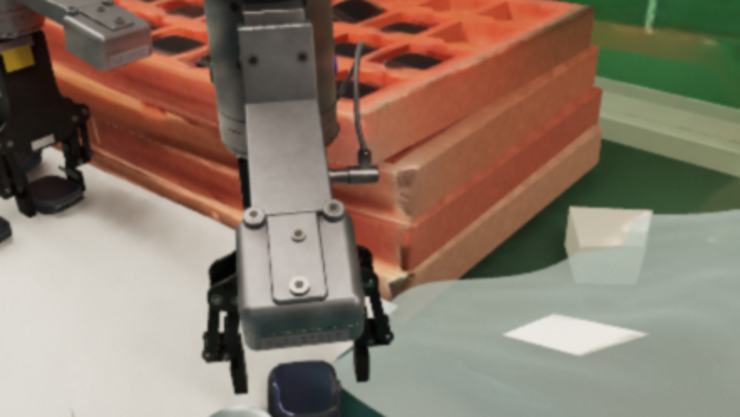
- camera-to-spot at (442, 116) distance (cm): 56.5
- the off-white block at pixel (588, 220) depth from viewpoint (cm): 63.5
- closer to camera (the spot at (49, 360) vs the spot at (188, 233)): spot at (49, 360)
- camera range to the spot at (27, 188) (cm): 65.4
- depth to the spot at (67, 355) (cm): 51.4
